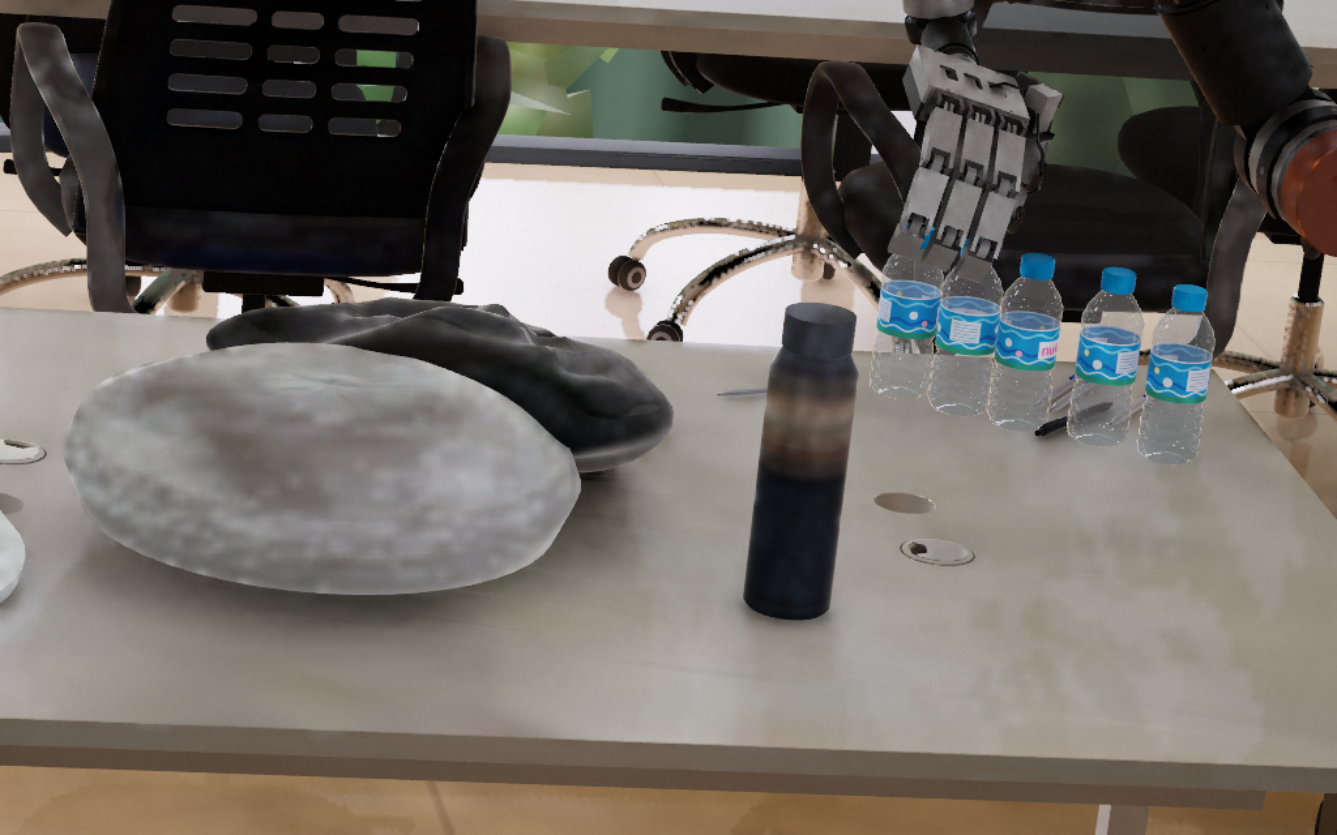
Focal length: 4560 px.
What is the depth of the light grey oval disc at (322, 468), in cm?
365.9
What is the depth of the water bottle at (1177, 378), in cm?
420.7
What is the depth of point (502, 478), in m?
3.619
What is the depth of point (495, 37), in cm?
572.5
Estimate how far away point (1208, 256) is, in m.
5.906
